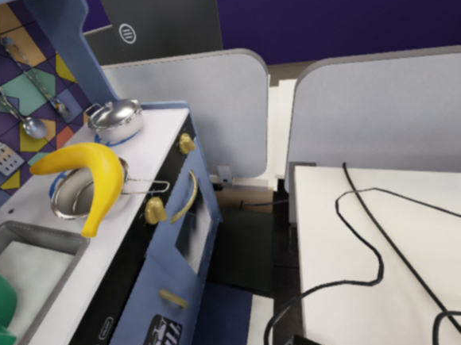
Next, the distance between the power cord at (437,300) and the oven door at (186,208). I need it in millimeters.
345
how long the silver pot lid at (115,117) in real life
I need it in millimeters.
92
